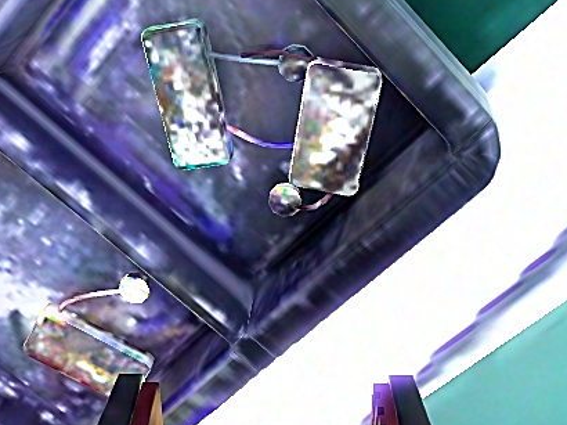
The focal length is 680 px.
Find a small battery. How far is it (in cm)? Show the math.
Pixel: (332, 157)
Edges: (309, 56), (335, 193)
Span in pixels = sqrt((335 - 309)^2 + (193 - 56)^2) = 139 px
Actual span: about 3.0 cm
Depth = focal length * actual span / span in pixels = 680 * 3.0 / 139 = 14.7 cm
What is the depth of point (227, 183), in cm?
15.6
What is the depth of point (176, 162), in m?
0.150
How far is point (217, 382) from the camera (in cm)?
15.7
